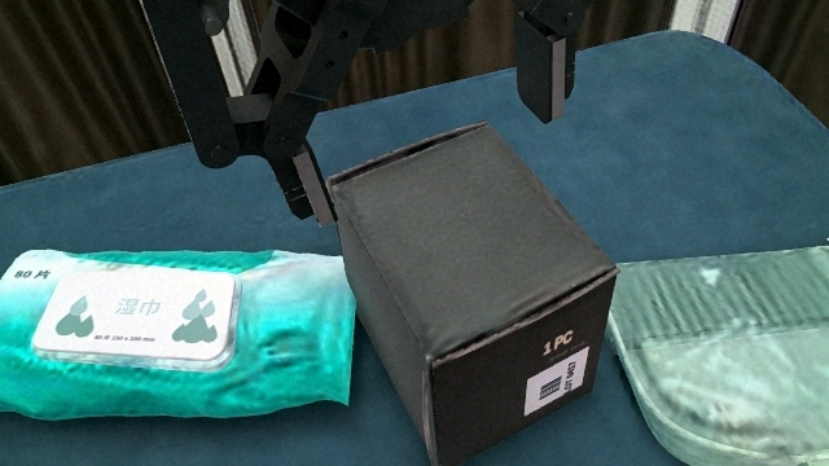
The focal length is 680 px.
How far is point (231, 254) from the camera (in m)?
0.36
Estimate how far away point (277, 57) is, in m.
0.20
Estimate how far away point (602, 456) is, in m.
0.32
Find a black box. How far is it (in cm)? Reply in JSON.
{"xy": [482, 267], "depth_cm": 27.7}
